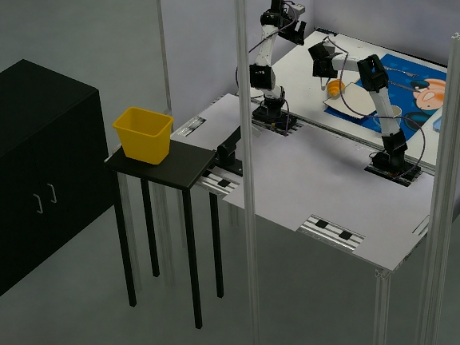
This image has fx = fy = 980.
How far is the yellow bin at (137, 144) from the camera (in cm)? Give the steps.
Physical span ≈ 22.9 cm
Edges: (113, 127), (169, 142)
Span in the image = sqrt((169 - 113)^2 + (142 - 127)^2) = 58 px
Distance from the camera = focal length * physical span / span in the image = 980 * 22.9 / 58 = 386.9 cm
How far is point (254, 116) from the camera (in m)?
4.306
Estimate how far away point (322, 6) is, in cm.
486.4
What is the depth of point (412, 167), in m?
3.985
